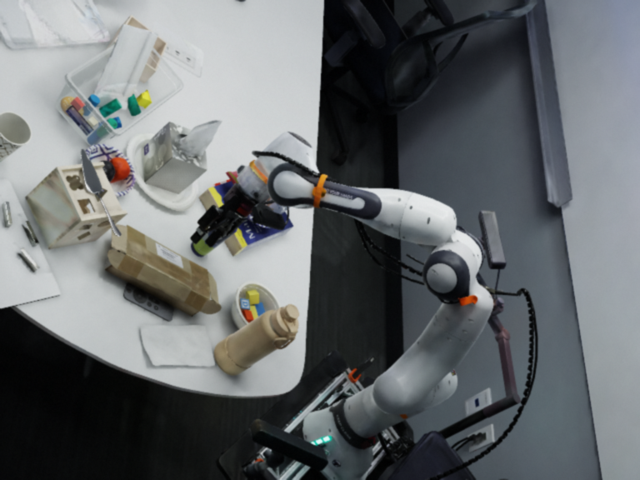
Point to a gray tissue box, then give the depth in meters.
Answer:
[167,175], 2.870 meters

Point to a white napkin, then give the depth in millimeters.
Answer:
(174,338), 2701 millimeters

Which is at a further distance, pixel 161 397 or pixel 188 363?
pixel 161 397

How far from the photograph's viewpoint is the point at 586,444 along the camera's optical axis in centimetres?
353.6

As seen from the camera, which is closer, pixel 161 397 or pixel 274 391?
pixel 274 391

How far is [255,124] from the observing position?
332.7cm

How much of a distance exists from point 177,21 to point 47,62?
565mm

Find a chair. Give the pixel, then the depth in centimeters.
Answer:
(374, 40), 431.7 centimeters

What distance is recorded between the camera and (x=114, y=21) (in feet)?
10.220

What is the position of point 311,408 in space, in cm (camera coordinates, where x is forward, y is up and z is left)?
(285.2, -43.2, 2.2)

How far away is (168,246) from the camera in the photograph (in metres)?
2.841

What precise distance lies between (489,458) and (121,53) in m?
1.910

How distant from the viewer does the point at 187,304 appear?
2.709m

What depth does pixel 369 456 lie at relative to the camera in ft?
9.152

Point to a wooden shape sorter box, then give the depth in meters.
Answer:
(75, 222), 2.502 meters

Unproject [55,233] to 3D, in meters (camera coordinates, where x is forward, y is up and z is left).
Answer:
(2.550, 0.014, 0.606)

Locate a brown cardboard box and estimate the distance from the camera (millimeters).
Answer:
(140, 256), 2649 millimeters

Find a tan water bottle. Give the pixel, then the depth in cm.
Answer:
(232, 359), 272.7 cm

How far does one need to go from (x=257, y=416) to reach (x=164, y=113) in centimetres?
126.1

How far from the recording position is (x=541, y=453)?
3.661 metres

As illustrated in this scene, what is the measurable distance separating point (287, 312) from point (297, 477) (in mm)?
414

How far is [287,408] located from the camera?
9.351 ft
